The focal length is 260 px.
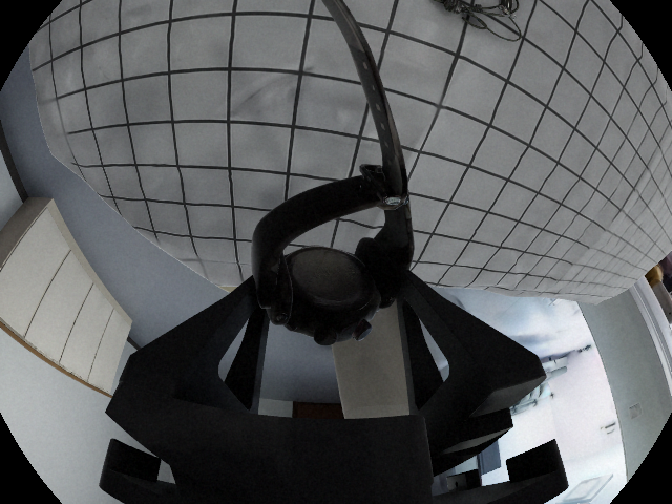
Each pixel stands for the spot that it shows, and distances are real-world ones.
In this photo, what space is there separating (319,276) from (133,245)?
1.68 meters

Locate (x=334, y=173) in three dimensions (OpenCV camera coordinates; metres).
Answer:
(-0.001, -0.059, 0.188)

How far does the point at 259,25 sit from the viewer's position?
105 millimetres

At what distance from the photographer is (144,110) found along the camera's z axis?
13.5cm

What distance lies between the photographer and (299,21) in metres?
0.10

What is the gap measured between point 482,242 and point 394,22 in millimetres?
221

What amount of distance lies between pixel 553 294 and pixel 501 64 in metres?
0.41

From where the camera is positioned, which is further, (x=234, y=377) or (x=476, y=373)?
(x=234, y=377)

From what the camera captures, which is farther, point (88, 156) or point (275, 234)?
point (88, 156)

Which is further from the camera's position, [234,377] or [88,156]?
[88,156]

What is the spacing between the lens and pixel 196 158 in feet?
0.56

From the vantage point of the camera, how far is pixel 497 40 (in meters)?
0.10

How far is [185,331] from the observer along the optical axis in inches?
2.36

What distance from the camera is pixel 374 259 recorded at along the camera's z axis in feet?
0.39

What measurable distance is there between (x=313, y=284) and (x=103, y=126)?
8.83 inches

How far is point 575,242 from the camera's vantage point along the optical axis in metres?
0.24

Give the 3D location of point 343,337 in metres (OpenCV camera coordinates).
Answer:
(0.003, 0.035, 0.102)
